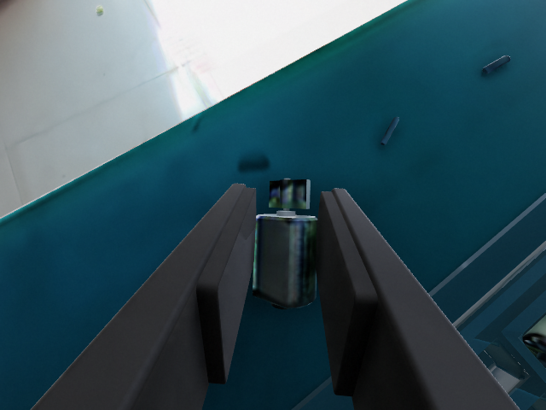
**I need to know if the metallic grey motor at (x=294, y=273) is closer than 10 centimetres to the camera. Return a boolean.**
true

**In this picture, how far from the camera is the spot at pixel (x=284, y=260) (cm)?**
~6.7 centimetres

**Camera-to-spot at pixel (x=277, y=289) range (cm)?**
~6.8 centimetres

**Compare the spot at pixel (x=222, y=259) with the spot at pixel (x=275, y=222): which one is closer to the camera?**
the spot at pixel (x=222, y=259)

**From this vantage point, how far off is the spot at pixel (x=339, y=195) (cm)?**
~6.3 centimetres

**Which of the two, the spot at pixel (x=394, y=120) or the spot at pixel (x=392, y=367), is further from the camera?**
the spot at pixel (x=394, y=120)

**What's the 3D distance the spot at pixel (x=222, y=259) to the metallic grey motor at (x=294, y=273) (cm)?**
~3.3 centimetres

